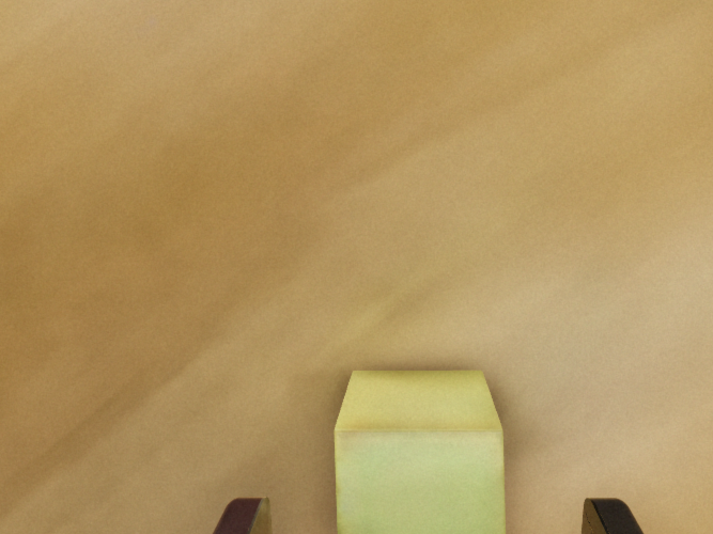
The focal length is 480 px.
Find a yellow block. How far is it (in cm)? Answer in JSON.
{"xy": [391, 504], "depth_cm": 9.5}
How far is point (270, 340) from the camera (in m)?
0.124
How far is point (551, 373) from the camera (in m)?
0.123
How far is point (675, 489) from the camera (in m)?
0.121
